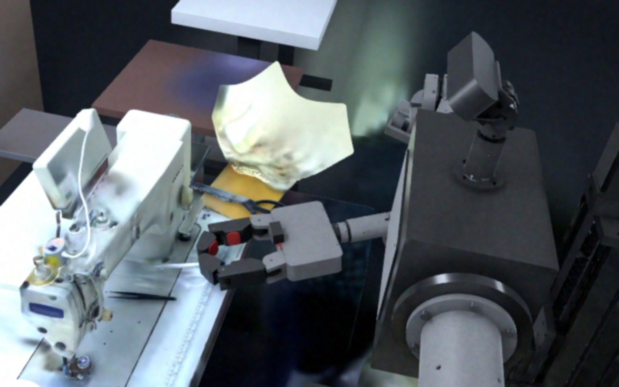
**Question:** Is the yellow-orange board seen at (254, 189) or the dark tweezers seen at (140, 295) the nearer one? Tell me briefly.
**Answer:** Going with the dark tweezers.

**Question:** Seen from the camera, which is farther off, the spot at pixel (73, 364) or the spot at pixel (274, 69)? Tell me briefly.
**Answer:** The spot at pixel (274, 69) is more distant.

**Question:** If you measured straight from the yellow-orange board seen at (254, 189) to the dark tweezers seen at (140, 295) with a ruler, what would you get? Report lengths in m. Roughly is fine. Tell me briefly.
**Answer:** 0.4 m

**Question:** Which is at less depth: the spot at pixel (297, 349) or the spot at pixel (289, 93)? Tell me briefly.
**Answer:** The spot at pixel (289, 93) is closest.

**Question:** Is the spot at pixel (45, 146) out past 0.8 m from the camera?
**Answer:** Yes

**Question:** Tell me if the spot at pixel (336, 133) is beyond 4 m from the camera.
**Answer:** No

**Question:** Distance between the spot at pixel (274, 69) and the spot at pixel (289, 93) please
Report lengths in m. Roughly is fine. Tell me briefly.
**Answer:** It comes to 0.2 m.

